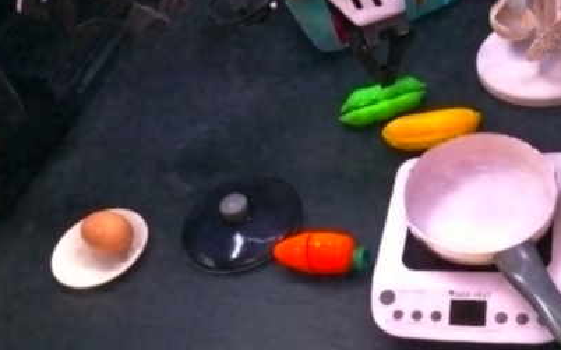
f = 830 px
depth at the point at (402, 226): 68.5 cm
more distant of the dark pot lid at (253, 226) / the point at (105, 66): the point at (105, 66)
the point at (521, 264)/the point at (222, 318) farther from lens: the point at (222, 318)
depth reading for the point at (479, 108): 81.5 cm
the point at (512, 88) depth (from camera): 80.2 cm
